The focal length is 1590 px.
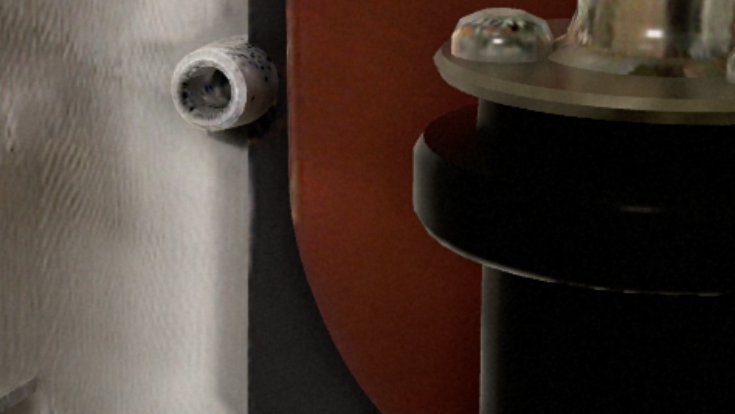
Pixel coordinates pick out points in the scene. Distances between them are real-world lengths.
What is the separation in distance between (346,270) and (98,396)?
22 mm

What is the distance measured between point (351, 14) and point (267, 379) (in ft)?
0.10

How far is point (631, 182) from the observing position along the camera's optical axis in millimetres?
76

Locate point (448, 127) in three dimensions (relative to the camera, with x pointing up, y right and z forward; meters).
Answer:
(0.004, 0.004, 0.087)

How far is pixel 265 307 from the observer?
130 mm

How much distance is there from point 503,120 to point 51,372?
52 millimetres

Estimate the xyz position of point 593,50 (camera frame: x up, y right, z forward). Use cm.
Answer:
(0.8, 1.2, 8.2)

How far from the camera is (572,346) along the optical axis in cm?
8.1

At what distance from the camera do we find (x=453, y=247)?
81mm

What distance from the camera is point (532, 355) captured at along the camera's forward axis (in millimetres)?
83

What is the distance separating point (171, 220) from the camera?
0.417 ft

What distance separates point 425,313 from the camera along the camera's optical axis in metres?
0.12

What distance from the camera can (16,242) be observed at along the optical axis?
116 mm

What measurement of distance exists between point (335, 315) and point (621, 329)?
1.93 inches
